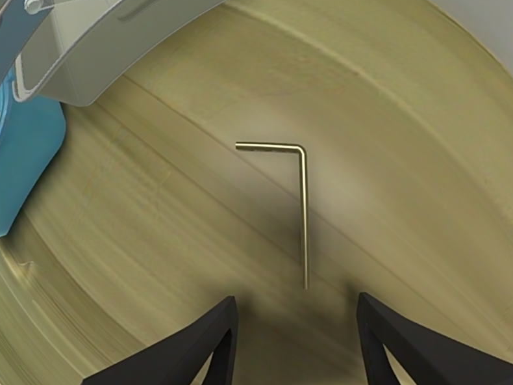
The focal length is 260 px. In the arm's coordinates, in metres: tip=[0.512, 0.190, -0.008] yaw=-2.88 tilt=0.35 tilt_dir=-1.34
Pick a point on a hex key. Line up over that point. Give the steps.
Hex key: at (302, 203)
Going straight down, the gripper lands at: (295, 283)
Error right in the picture: about 0.006 m
Error up in the picture: about 0.045 m
Picture right, in the arm's axes = (cos(yaw), sin(yaw)) = (cos(-2.88), sin(-2.88)) = (-0.966, -0.259)
Picture up, in the arm's axes = (-sin(yaw), cos(yaw)) = (0.259, -0.966)
Move = error right * picture right + error up * picture up = 0.006 * (-0.966, -0.259) + 0.045 * (0.259, -0.966) = (0.006, -0.045) m
Goal = tip + move = (0.512, 0.190) + (0.006, -0.045) = (0.518, 0.145) m
Distance to move = sqrt(0.006^2 + (-0.045)^2) = 0.045 m
Lined up before the move (within 0.02 m)? 0.045 >= 0.02, so no
